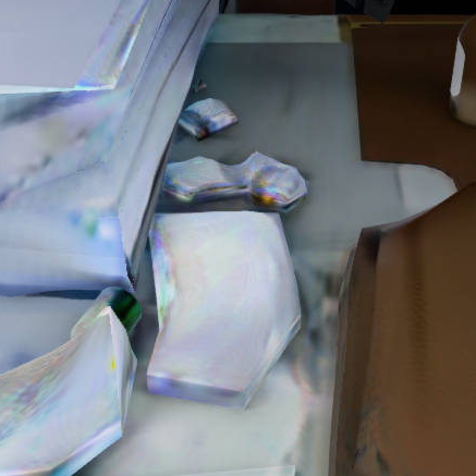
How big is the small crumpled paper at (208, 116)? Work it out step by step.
True size: about 5.4 cm
Endpoints: (184, 128), (228, 107)
Size in the image = sqrt((228 - 184)^2 + (128 - 107)^2) = 49 px
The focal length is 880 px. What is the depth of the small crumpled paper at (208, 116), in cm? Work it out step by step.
Depth = focal length * true size / size in the image = 880 * 5.4 / 49 = 97.0 cm
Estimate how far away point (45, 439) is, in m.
0.594
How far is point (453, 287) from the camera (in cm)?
62.3
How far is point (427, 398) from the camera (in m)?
0.564
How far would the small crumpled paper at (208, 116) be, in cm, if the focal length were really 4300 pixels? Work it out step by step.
Depth = focal length * true size / size in the image = 4300 * 5.4 / 49 = 473.9 cm
